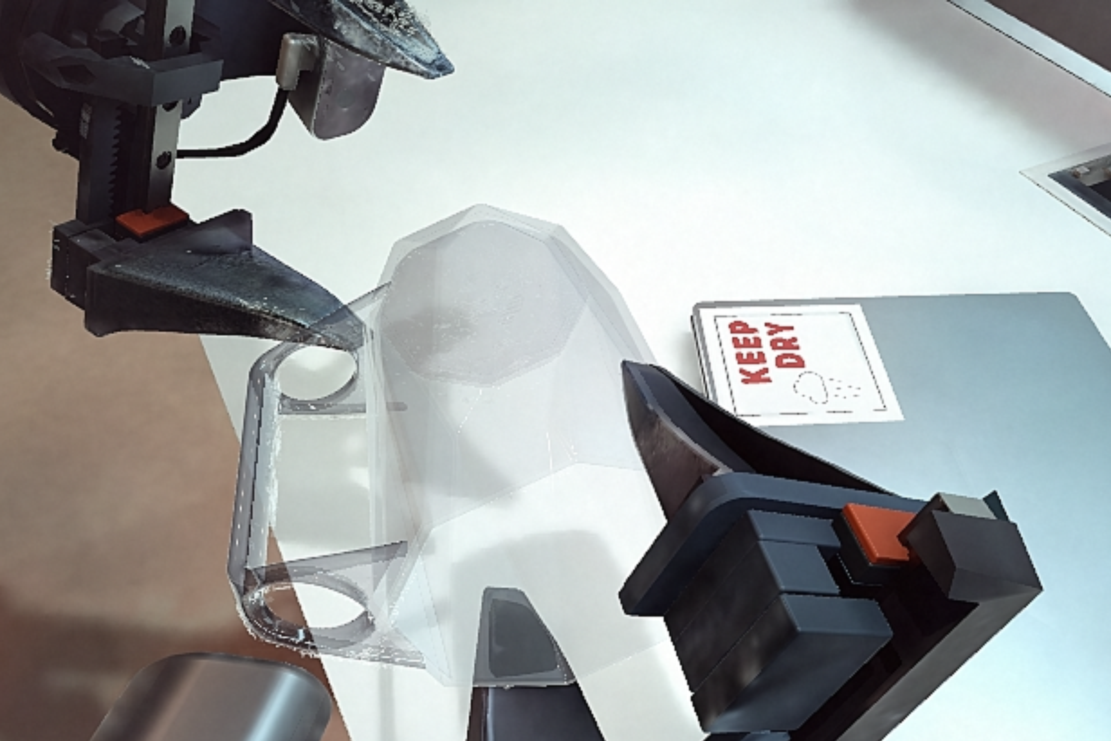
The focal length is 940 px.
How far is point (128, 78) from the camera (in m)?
0.250
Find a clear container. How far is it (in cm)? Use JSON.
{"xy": [504, 429], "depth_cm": 18.3}
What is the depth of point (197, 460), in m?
1.407
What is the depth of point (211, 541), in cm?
131.1
